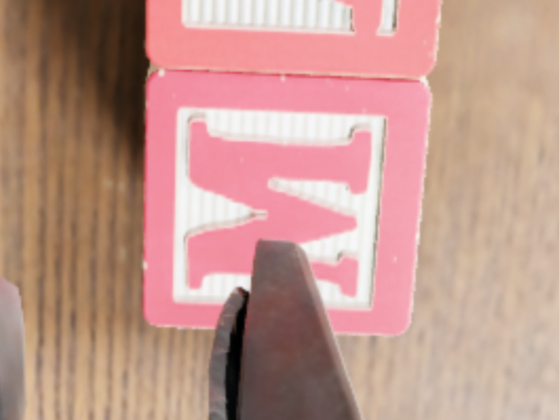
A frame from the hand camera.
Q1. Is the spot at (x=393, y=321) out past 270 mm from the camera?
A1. Nope

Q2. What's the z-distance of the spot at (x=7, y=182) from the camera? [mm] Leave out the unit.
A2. 184

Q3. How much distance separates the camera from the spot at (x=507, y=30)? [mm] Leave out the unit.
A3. 176

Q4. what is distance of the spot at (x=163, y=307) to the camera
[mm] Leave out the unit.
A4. 157

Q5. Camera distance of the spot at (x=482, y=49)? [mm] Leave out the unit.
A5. 177

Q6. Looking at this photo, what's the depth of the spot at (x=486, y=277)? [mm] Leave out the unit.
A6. 190

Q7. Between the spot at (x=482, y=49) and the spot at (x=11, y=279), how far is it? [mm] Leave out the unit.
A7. 68

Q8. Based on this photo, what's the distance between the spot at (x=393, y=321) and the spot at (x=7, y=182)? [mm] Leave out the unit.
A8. 57

